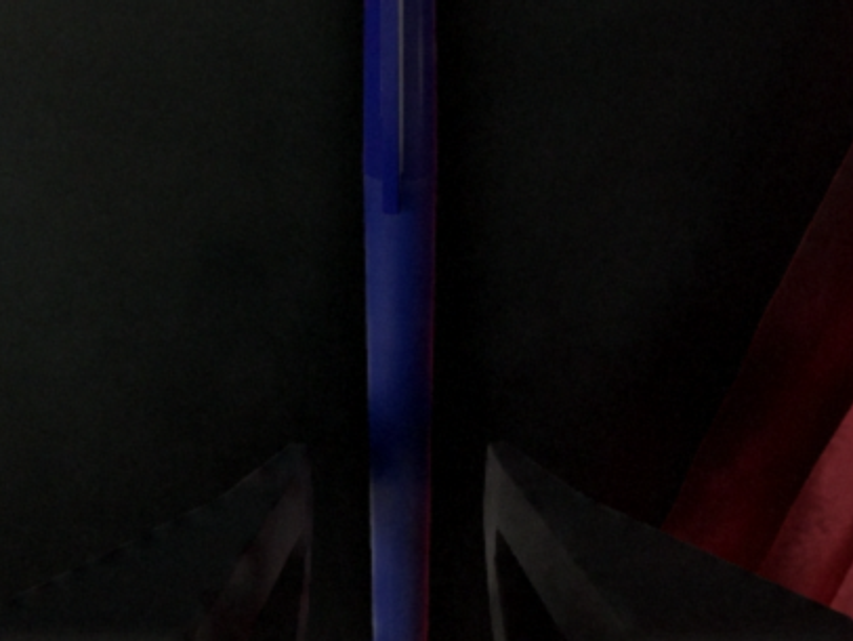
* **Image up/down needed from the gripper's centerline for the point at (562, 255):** up
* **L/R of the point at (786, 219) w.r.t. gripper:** right
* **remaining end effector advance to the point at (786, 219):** 0.3 in
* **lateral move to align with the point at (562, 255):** 0.9 in to the right
